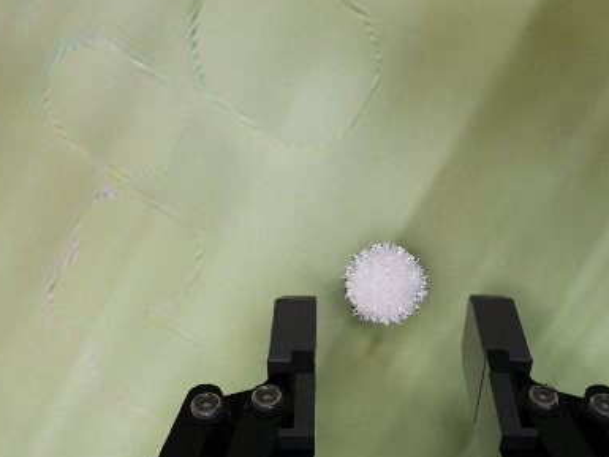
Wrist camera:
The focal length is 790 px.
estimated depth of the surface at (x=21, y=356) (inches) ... 7.5
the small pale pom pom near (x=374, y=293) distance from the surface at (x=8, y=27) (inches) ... 4.0
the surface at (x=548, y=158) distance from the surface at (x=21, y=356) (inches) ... 5.2
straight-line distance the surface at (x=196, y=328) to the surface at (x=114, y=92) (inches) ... 2.3
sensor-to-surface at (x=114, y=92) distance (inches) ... 7.1
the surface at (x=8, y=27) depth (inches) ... 7.1
